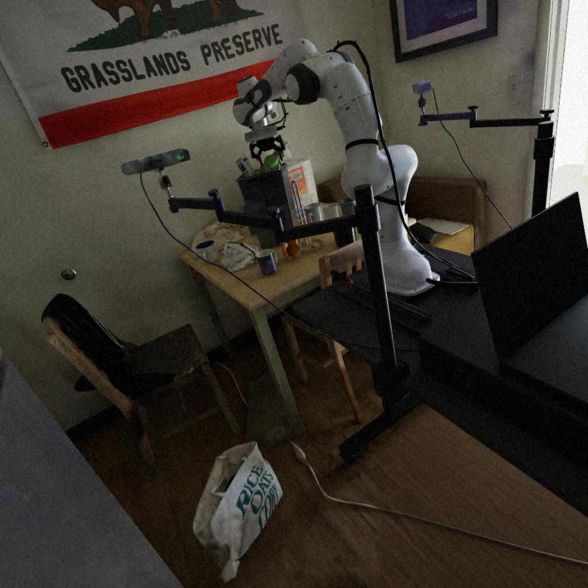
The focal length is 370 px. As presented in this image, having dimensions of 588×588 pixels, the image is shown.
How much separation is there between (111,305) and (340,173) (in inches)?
65.01

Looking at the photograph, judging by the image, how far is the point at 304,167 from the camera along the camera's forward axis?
2.015 m

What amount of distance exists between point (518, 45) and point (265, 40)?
124.5cm

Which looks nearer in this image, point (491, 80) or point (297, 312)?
point (297, 312)

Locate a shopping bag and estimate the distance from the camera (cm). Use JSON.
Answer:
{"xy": [238, 522], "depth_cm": 132.6}

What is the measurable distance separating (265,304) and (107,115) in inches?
46.34

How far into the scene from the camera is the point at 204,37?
1.833 meters

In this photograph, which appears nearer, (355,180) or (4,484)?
(4,484)

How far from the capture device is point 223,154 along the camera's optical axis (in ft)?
6.767

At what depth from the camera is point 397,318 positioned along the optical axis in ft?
3.502

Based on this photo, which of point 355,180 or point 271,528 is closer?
point 355,180

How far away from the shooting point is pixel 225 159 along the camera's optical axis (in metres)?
2.080

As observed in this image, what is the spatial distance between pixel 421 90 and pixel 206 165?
1.172m

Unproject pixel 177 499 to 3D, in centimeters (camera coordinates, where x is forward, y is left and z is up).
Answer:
(164.0, 51.4, -91.0)

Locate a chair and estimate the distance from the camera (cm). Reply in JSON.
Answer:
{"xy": [341, 377], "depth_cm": 167.1}

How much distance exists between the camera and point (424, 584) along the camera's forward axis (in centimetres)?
116.9

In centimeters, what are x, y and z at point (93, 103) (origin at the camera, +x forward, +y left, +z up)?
(167.9, 90.6, 86.5)

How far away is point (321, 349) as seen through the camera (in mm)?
2302

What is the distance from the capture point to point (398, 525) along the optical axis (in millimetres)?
1334
